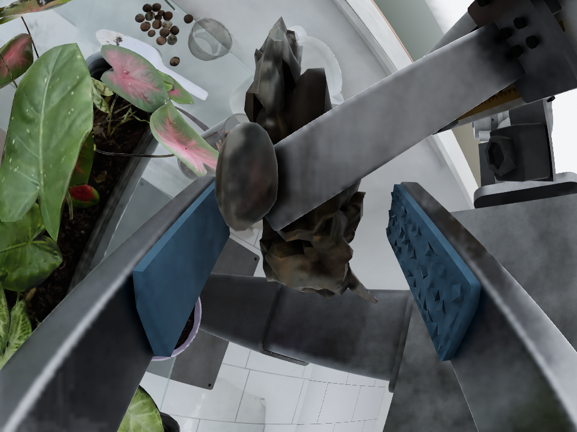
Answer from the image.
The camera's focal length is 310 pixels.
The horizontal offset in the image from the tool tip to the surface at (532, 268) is 23 cm right.
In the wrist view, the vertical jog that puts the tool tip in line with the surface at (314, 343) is 30 cm down.
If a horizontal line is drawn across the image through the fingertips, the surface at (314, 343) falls below it.
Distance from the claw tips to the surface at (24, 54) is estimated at 33 cm.
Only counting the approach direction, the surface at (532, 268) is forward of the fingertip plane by 13 cm.
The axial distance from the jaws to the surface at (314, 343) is 22 cm.
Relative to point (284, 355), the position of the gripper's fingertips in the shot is higher.
